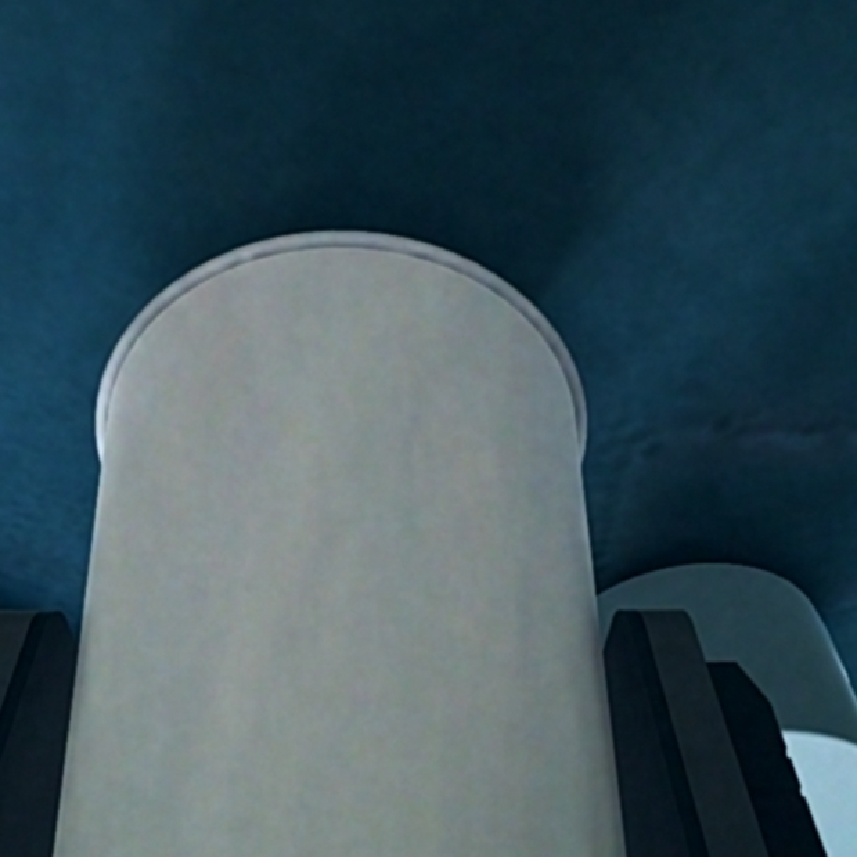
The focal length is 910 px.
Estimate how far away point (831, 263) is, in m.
0.158
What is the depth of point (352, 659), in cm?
7.5
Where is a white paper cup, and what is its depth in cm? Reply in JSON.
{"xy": [274, 686], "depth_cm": 7.4}
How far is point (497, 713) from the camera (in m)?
0.075
